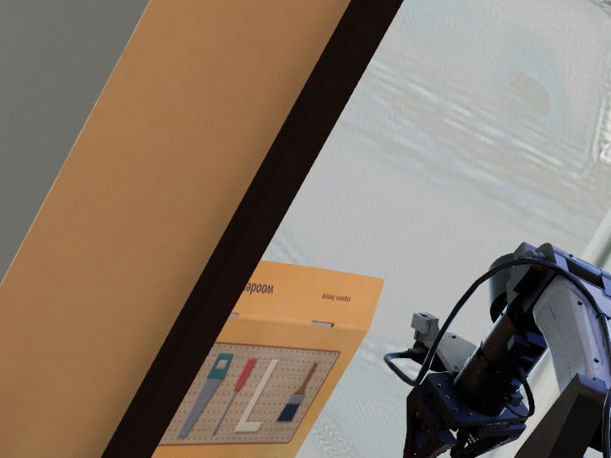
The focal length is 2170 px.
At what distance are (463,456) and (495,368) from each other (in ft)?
0.47

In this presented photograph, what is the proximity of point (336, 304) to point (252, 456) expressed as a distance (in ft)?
0.63

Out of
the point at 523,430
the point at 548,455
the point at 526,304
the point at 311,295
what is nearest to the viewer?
the point at 548,455

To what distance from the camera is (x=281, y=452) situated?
7.895 ft

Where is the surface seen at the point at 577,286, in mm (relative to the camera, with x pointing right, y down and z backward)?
(248, 53, -1968)

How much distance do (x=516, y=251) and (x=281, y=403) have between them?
1.176 feet

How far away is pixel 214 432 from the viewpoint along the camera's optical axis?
2.27 m

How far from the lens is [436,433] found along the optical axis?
2087 millimetres

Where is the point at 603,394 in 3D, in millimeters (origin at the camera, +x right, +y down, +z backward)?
(251, 139, -1820)

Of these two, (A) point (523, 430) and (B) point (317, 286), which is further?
(B) point (317, 286)

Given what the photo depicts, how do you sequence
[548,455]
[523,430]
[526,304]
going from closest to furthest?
[548,455] < [526,304] < [523,430]

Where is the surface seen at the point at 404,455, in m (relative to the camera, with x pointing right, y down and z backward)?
(0.099, 0.224, -2.147)

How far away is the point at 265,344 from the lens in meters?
2.25

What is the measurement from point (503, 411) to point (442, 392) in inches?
2.60

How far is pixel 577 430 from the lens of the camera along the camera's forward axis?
1.81 m

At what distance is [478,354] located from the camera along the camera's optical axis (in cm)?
208.8

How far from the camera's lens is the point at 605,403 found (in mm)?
1734

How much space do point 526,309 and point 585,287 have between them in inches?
2.77

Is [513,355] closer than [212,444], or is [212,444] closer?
[513,355]

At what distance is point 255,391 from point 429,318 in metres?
0.24

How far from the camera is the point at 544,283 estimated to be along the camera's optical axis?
1997 millimetres

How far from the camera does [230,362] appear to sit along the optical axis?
2.21 meters
